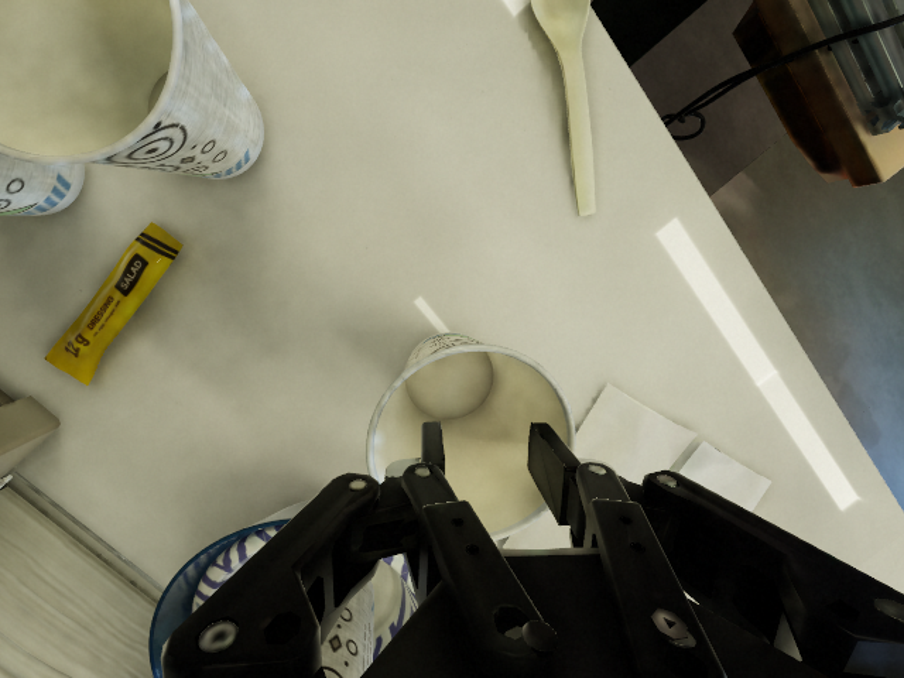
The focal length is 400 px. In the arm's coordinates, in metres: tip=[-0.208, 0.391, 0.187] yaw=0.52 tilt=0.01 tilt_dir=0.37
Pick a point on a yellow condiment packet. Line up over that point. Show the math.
Yellow condiment packet: at (75, 351)
Going straight down, the gripper lands at: (456, 372)
Error right in the image ≈ -0.234 m
Error up in the image ≈ 0.013 m
Image right, in the arm's axes = (cos(yaw), sin(yaw)) = (cos(0.52), sin(0.52)) = (0.868, 0.497)
Image up, in the arm's axes = (-sin(yaw), cos(yaw)) = (-0.497, 0.868)
Move = error right * image right + error up * image up = -0.234 * (0.868, 0.497) + 0.013 * (-0.497, 0.868) = (-0.210, -0.105) m
Goal = tip + move = (-0.208, 0.391) + (-0.210, -0.105) = (-0.418, 0.286) m
Length of the move = sqrt((-0.210)^2 + (-0.105)^2) = 0.235 m
Lined up already (within 0.02 m)? 0.235 >= 0.02, so no
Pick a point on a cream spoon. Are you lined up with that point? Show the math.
Cream spoon: at (555, 17)
Going straight down, the gripper lands at: (456, 372)
Error right in the image ≈ 0.053 m
Error up in the image ≈ 0.216 m
Image right, in the arm's axes = (cos(yaw), sin(yaw)) = (cos(0.52), sin(0.52)) = (0.868, 0.497)
Image up, in the arm's axes = (-sin(yaw), cos(yaw)) = (-0.497, 0.868)
Move = error right * image right + error up * image up = 0.053 * (0.868, 0.497) + 0.216 * (-0.497, 0.868) = (-0.061, 0.214) m
Goal = tip + move = (-0.208, 0.391) + (-0.061, 0.214) = (-0.269, 0.605) m
Length of the move = sqrt((-0.061)^2 + 0.214^2) = 0.223 m
Lined up (within 0.02 m)? 0.223 >= 0.02, so no
